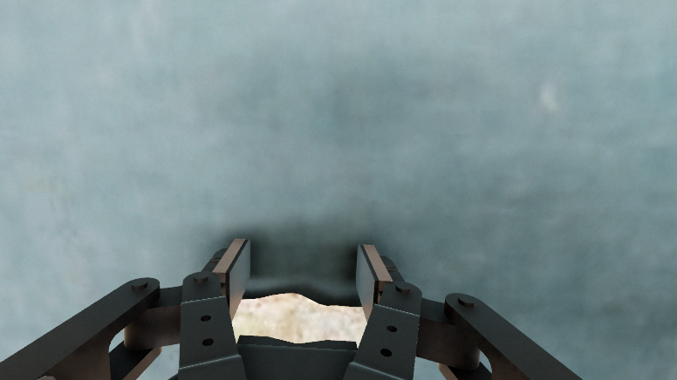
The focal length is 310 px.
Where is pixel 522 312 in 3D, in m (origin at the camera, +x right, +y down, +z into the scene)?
(0.088, 0.059, 0.170)

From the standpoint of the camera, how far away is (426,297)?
164mm

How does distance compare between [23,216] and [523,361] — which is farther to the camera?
[23,216]

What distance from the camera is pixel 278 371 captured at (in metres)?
0.071

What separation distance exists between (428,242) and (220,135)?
0.110 meters

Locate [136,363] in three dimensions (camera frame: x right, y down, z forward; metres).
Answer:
(-0.062, 0.053, 0.091)

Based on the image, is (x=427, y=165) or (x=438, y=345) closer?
(x=438, y=345)

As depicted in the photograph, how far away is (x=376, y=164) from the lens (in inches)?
5.74

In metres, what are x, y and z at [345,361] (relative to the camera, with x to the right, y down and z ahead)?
(0.001, 0.040, 0.077)

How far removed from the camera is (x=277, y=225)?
0.149m

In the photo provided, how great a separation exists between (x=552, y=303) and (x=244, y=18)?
0.645 ft

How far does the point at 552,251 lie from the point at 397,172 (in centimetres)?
8.3

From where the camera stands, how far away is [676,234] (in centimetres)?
16.6

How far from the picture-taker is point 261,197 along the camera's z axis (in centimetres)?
14.5

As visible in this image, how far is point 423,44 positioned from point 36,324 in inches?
9.37

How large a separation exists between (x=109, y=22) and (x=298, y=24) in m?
0.083

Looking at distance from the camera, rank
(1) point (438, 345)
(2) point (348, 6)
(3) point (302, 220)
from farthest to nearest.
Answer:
(3) point (302, 220), (2) point (348, 6), (1) point (438, 345)

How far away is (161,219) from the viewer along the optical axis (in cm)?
14.3

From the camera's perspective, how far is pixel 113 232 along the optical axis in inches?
5.60

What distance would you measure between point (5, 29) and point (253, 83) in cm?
11.3

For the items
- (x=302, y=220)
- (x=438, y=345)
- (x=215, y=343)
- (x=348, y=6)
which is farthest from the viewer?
(x=302, y=220)

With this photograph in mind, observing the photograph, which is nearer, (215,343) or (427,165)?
(215,343)

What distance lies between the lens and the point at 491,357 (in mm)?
89
